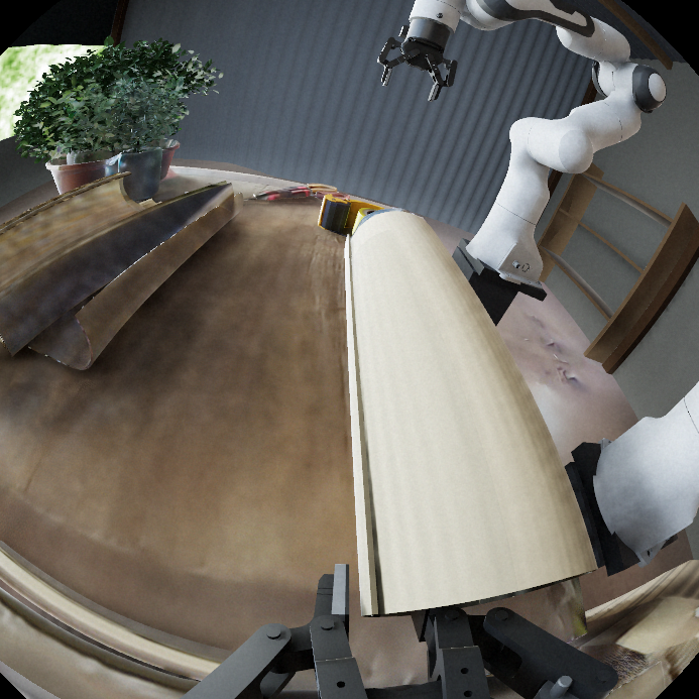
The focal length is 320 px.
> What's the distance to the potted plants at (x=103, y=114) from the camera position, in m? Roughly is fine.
About 0.36m from the camera.
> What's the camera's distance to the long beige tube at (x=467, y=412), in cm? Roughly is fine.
I'd say 13cm.
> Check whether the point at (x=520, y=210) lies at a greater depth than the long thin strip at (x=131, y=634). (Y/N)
Y
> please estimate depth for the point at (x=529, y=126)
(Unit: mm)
Estimated at 492mm.
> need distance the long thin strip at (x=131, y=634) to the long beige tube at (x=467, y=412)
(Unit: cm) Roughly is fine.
It comes to 21cm.
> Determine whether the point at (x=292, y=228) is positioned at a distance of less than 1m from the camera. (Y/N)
Y
